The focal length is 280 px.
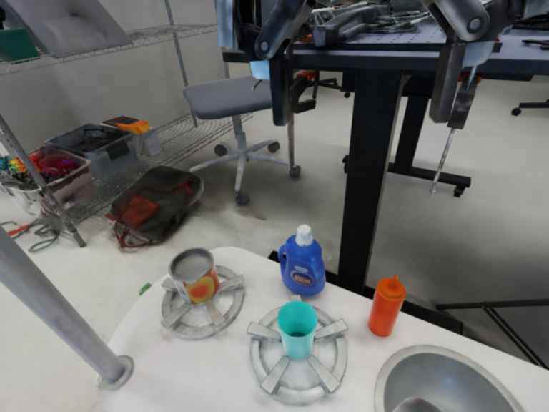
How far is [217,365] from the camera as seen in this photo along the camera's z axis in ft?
1.233

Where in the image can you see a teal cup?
(300,322)

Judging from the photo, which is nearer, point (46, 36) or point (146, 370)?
point (146, 370)

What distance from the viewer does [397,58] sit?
15.47 inches

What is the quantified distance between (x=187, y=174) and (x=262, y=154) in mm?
433

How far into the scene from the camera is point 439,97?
149 millimetres

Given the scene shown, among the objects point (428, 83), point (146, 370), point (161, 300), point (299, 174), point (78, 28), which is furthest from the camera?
point (299, 174)

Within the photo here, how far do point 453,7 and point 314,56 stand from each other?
0.356 meters

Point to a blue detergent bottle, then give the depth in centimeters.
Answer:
(309,265), 40.3 centimeters

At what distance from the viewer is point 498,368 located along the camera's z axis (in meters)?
0.351

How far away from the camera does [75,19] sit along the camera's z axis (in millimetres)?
1041

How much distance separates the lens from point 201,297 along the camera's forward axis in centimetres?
41.9

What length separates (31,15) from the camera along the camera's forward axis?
95.7cm

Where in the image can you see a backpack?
[147, 214]

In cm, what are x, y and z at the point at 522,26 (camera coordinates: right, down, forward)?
(45.1, -32.6, 50.7)

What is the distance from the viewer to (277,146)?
1803 mm

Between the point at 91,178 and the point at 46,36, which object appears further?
the point at 91,178

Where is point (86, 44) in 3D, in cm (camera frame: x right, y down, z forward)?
(-72.2, -61.8, 106.9)

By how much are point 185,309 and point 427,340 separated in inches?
13.64

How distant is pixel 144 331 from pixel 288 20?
17.60 inches

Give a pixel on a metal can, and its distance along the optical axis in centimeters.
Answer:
[196,292], 40.8 centimeters

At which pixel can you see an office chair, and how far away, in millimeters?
[216,100], 1221 millimeters
